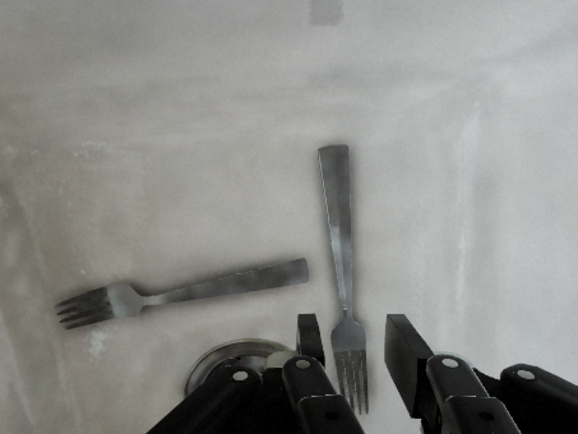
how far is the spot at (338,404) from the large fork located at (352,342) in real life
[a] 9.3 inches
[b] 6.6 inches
[a] 9.3 inches
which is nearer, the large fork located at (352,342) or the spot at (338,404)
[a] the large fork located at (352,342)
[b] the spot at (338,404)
[b] the spot at (338,404)
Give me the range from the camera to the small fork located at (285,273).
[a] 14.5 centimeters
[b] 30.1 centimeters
[b] 30.1 centimeters
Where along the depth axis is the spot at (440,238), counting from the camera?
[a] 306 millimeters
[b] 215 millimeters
[a] 306 millimeters
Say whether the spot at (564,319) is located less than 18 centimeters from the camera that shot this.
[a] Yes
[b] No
[b] No
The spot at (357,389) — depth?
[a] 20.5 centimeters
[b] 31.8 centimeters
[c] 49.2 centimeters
[b] 31.8 centimeters
